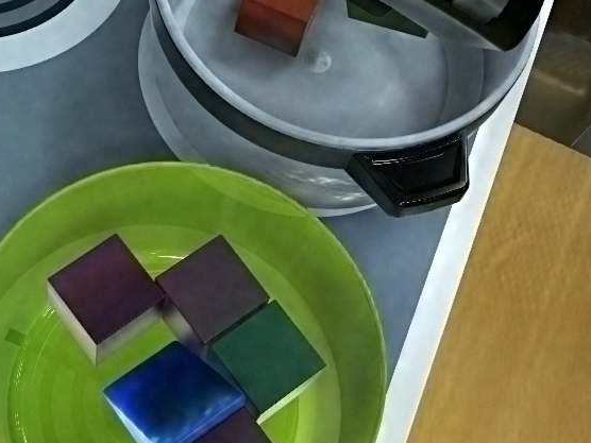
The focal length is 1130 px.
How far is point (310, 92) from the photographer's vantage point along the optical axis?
0.40 m

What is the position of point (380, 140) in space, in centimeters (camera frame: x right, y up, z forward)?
(2.5, 2.4, 33.1)

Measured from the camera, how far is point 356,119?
39.9cm

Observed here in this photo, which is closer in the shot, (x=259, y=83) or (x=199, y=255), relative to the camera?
(x=199, y=255)

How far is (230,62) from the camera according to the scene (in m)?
0.40

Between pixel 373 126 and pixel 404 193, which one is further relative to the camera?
pixel 373 126

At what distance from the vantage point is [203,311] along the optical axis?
0.34 metres

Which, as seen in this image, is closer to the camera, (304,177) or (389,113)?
(304,177)

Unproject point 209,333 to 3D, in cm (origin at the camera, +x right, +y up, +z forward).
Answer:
(-2.5, -3.3, 33.3)

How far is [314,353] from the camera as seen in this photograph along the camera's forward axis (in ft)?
1.10

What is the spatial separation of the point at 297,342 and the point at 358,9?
10.1 centimetres

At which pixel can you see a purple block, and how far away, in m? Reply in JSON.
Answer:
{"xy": [94, 283], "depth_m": 0.333}

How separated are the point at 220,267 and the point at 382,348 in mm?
56

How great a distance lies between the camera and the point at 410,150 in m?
0.34

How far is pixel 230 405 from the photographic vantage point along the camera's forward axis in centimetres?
32.0

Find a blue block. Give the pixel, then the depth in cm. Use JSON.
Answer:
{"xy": [187, 385], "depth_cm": 33.3}

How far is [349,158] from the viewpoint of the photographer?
336mm

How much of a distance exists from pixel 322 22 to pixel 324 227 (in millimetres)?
109

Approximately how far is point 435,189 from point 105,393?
11.7 cm
